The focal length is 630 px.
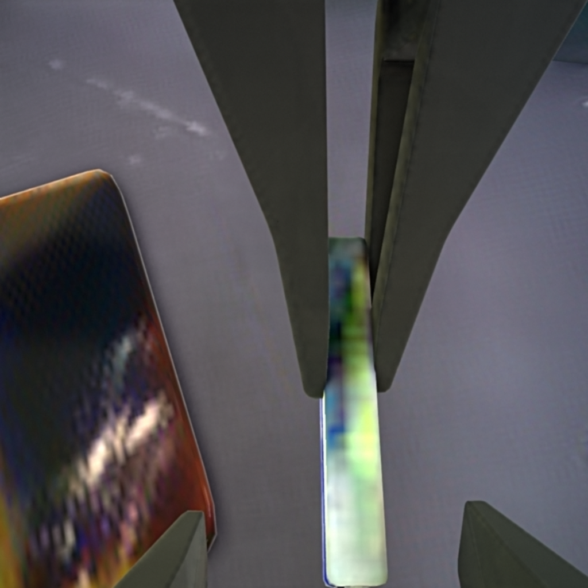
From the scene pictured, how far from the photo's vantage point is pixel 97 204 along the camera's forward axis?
258 millimetres

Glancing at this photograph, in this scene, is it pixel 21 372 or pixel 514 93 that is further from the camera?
pixel 21 372

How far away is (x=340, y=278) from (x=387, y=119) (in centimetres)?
3.3

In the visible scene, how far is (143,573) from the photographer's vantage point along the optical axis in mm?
76

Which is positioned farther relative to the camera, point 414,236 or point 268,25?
point 414,236

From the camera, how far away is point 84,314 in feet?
0.777

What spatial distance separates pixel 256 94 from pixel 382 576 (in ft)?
0.234

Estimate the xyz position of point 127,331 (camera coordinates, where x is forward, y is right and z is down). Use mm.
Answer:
(234, -62, 14)

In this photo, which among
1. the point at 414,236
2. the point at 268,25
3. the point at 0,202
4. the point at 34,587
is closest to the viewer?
the point at 268,25

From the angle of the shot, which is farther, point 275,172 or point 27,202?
point 27,202

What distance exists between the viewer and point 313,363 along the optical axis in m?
0.105

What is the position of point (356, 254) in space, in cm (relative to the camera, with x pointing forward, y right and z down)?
(11.9, 1.2, -0.7)

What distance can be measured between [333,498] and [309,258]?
38mm

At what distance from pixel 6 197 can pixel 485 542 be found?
0.780 ft

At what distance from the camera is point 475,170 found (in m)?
0.087

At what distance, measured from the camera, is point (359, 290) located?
115 mm

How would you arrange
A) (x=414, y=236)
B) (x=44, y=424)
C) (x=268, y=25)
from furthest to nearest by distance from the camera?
1. (x=44, y=424)
2. (x=414, y=236)
3. (x=268, y=25)

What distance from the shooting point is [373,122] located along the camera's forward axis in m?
0.126

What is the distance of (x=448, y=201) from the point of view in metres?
0.090

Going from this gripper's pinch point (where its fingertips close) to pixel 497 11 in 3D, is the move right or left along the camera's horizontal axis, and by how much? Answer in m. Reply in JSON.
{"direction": "right", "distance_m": 0.018}

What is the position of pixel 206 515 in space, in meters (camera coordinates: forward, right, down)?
(0.206, -0.029, 0.073)

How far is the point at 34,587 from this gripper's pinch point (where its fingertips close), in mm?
141

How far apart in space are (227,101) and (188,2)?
0.012 metres

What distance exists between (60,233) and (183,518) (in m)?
0.185

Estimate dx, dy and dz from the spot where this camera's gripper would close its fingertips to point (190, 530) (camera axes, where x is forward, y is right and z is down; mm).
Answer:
(-11, -21, -5)

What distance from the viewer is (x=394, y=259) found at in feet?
0.314

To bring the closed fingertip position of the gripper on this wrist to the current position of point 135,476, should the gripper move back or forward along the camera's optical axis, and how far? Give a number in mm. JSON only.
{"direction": "forward", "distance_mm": 112}
